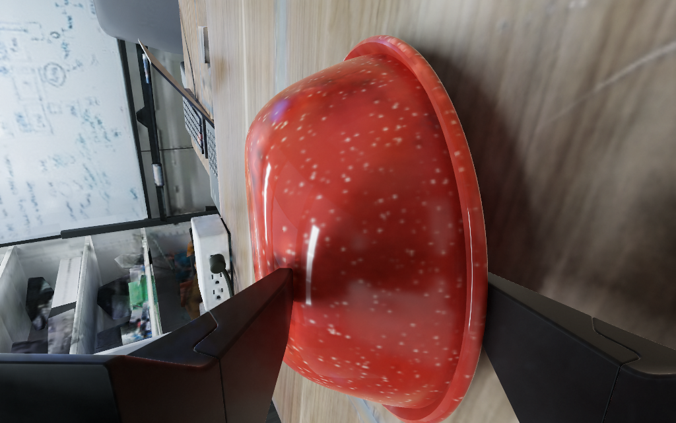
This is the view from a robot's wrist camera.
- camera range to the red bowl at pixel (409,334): 10.2 cm
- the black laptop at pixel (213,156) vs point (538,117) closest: point (538,117)
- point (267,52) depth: 29.9 cm
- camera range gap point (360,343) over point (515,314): 2.5 cm
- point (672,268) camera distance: 8.7 cm
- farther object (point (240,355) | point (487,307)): point (487,307)
